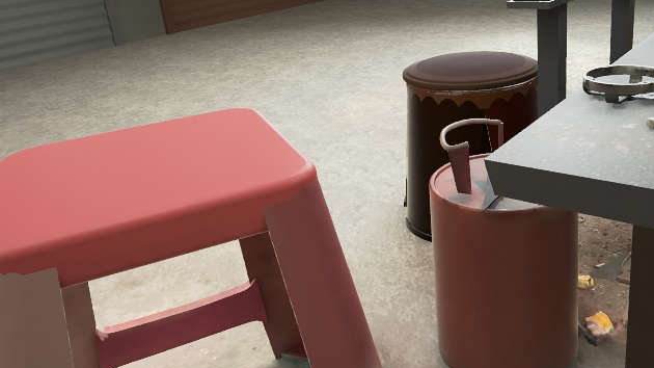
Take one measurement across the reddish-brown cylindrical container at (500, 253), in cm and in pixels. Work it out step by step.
Actual size: about 22.4 cm
Edge pixels: (433, 257), (578, 250)
Size in the image = sqrt((578 - 433)^2 + (257 - 250)^2) = 145 px
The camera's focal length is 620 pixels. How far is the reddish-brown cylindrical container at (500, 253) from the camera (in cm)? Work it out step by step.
Distance = focal length * actual size / size in the image = 620 * 22.4 / 145 = 95.8 cm
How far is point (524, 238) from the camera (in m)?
0.882
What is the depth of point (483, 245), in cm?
89.4
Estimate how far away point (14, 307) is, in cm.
51.1
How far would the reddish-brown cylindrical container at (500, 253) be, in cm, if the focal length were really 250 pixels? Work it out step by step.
Distance = focal length * actual size / size in the image = 250 * 22.4 / 145 = 38.6 cm
